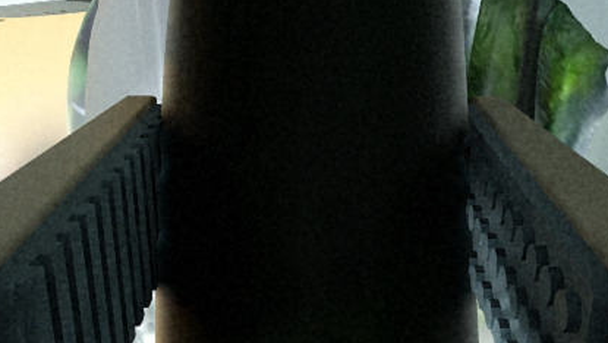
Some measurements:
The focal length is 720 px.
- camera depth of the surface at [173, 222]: 3 inches
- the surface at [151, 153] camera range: 3 inches
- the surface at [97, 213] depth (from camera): 3 inches
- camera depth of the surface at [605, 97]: 18 inches
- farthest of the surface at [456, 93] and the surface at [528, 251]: The surface at [456, 93]
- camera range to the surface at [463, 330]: 3 inches
